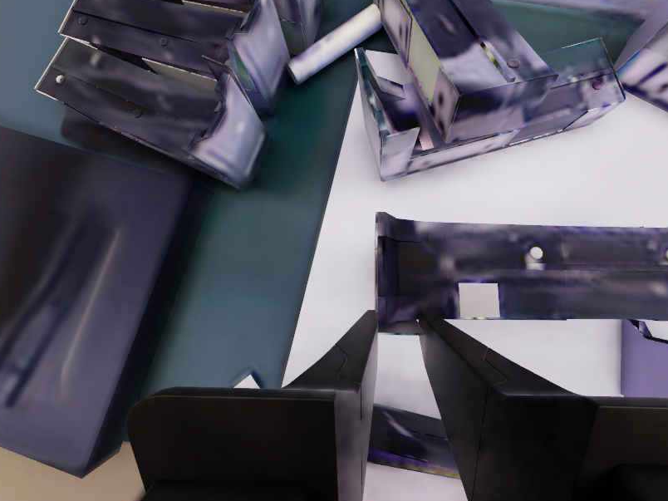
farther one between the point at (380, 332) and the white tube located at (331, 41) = white tube located at (331, 41)
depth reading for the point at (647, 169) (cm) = 14.4
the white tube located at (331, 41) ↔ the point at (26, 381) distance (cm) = 30.0
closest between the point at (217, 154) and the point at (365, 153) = point at (217, 154)
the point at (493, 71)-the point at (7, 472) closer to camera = point at (493, 71)
